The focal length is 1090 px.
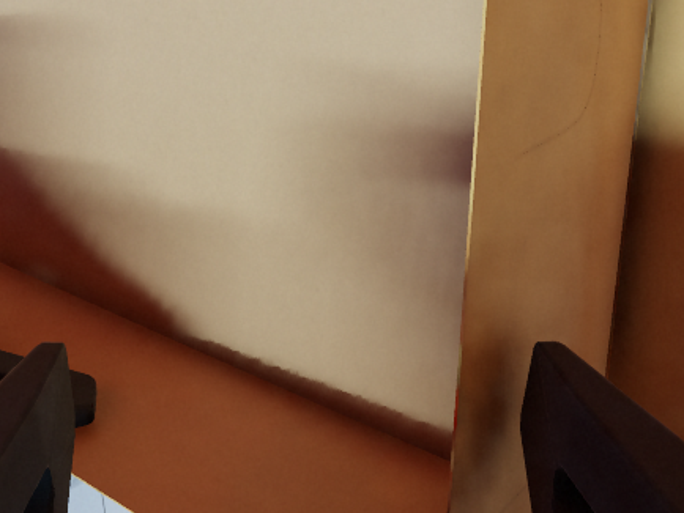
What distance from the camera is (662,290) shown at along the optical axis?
164 millimetres

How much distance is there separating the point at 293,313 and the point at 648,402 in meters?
0.069

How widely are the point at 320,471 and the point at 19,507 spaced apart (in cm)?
9.0

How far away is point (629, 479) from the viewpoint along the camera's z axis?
10.0 cm

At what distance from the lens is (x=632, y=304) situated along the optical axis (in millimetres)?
167

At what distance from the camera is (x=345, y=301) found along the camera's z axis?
200 mm

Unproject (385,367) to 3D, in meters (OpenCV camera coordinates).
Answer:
(0.008, 0.020, 0.198)

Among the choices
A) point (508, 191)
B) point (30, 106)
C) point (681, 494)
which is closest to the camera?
point (681, 494)

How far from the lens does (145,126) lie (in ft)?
0.735

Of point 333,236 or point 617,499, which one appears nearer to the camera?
point 617,499

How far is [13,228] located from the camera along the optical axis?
26.8 cm

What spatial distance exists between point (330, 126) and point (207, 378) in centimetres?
6.1

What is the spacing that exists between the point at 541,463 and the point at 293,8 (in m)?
0.097

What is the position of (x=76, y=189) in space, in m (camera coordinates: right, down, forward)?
(-0.061, -0.015, 0.246)

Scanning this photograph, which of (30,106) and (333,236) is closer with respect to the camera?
(333,236)

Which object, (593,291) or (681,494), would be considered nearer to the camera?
(681,494)

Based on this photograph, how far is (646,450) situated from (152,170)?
0.146 m

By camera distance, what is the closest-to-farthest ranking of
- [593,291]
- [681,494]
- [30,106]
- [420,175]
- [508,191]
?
[681,494], [508,191], [593,291], [420,175], [30,106]

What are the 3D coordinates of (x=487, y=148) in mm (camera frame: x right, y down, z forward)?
(15, -11, 116)

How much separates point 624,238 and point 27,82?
0.147 m

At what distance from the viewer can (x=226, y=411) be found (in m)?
0.207

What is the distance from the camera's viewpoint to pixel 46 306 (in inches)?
9.89

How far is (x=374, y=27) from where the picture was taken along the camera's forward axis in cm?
18.0
